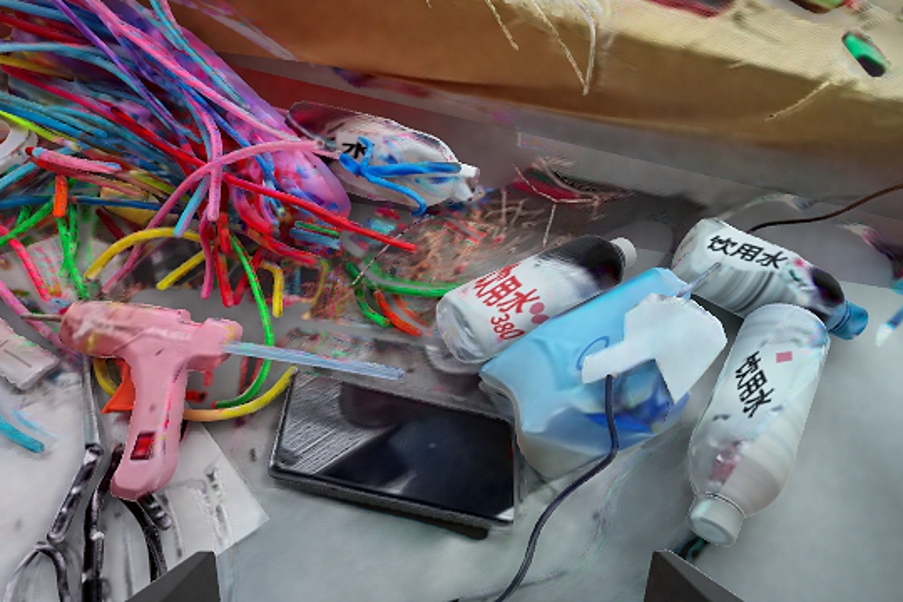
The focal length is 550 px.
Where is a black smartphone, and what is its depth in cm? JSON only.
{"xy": [400, 427], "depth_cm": 36.1}
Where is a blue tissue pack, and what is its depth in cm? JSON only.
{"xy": [659, 348], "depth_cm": 35.2}
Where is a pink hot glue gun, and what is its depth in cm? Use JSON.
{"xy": [159, 365], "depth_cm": 32.1}
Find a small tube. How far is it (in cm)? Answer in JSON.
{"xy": [14, 367], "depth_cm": 33.3}
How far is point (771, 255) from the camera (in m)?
0.44
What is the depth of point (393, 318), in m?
0.40
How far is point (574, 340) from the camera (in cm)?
36.8
